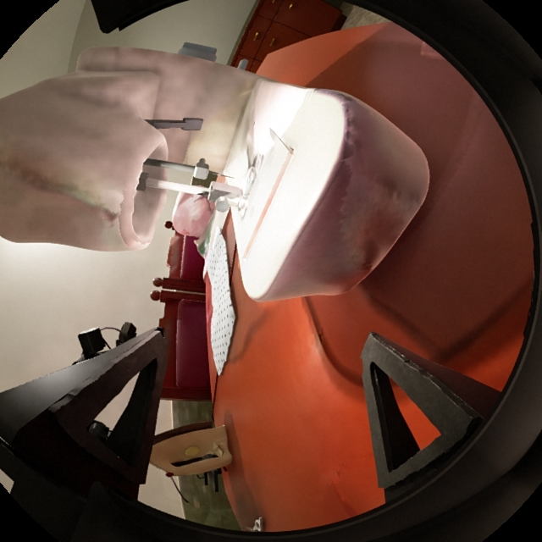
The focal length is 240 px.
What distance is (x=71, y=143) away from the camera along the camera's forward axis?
7.0 cm

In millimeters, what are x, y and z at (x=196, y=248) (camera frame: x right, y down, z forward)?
(-366, -110, 1113)

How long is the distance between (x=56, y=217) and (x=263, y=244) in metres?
0.123

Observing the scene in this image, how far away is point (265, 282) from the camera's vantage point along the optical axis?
0.126 meters

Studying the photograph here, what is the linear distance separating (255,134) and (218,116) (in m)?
0.123

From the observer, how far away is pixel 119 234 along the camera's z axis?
0.105 meters

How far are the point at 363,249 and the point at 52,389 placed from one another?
0.135m

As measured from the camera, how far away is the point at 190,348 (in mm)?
774

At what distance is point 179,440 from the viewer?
1.355 feet

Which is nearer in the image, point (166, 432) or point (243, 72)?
point (243, 72)

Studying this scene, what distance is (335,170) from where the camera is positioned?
8.0cm

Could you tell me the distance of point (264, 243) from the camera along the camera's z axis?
13.2 centimetres

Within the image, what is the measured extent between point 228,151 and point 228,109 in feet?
0.189

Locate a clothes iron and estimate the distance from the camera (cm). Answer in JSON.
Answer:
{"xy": [173, 446], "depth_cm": 39.7}

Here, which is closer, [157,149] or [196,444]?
[157,149]

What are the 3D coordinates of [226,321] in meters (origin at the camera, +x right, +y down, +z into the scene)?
(-0.100, 0.113, 0.517)

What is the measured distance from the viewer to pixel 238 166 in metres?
0.224

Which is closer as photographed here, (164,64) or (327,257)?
(327,257)

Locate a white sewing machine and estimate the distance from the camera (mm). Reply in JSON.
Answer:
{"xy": [100, 185], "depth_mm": 85}

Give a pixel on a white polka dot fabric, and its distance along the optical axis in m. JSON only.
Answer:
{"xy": [218, 268], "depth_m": 0.673}
